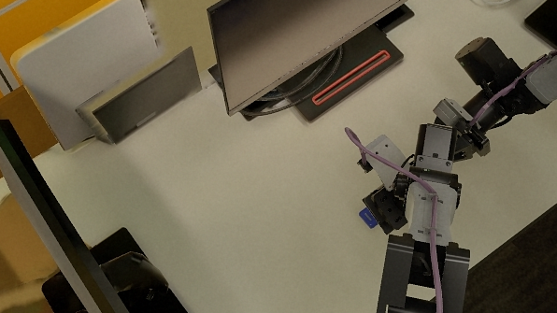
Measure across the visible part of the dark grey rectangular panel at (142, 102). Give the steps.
Real size: about 19.3 cm
Edges: (104, 128), (197, 67)
Size in the image = sqrt((197 - 104)^2 + (128 - 67)^2) = 111 px
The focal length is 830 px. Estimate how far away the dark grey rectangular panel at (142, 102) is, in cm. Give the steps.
Distance from the camera = focal length * real size / size in the image = 830 * 19.3 / 111 = 144.3 cm
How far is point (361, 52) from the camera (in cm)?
155.9
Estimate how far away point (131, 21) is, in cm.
135.3
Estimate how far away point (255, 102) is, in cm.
152.6
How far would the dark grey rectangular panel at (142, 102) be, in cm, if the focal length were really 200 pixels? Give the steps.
Distance from the camera = focal length * real size / size in the image = 200 * 19.3 / 111 = 34.8 cm
